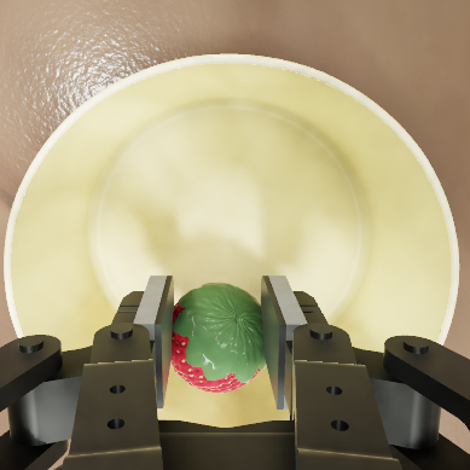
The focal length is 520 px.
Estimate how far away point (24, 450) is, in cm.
10.5
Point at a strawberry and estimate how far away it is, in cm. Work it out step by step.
Position in the image: (199, 329)
Opposite edges: (211, 282), (221, 392)
Size in pixels = sqrt((221 - 211)**2 + (392 - 282)**2) = 110 px
Physical size ~ 3.2 cm
Distance = focal length * physical size / size in pixels = 520 * 3.2 / 110 = 15.1 cm
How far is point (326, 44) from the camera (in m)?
0.162
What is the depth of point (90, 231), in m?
0.177
